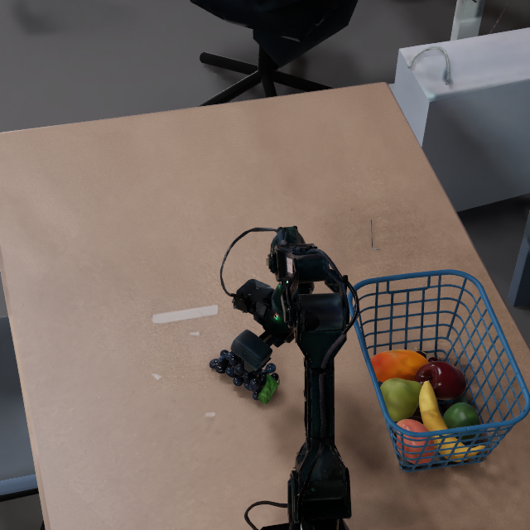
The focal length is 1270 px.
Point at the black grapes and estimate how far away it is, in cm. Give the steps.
Pixel: (252, 383)
Endpoints: (221, 350), (275, 390)
Apparent span = √((275 - 221)² + (390 - 350)²) = 67 px
True span ≈ 12.3 cm
Depth = focal length · true span / apparent span = 1270 · 12.3 / 67 = 233.1 cm
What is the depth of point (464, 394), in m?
2.256
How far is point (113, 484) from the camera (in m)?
2.094
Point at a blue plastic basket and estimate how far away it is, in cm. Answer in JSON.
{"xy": [378, 390], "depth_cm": 202.9}
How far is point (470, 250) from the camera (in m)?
2.514
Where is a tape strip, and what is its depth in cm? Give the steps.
Pixel: (201, 312)
Endpoints: (152, 319), (217, 310)
Apparent span = √((217 - 152)² + (319 - 310)²) = 66 px
True span ≈ 12.3 cm
Depth = focal length · true span / apparent span = 1270 · 12.3 / 66 = 236.7 cm
